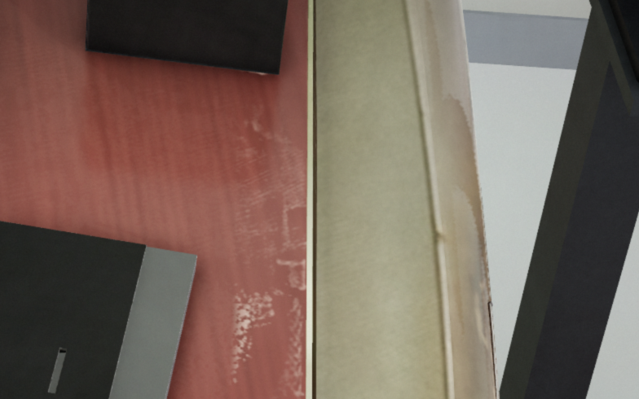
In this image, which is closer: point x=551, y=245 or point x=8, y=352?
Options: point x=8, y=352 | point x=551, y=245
point x=8, y=352
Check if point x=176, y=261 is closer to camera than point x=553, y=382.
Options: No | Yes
Yes
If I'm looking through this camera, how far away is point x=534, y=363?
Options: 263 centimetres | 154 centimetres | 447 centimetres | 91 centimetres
154 centimetres
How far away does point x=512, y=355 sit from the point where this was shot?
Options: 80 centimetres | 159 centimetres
159 centimetres
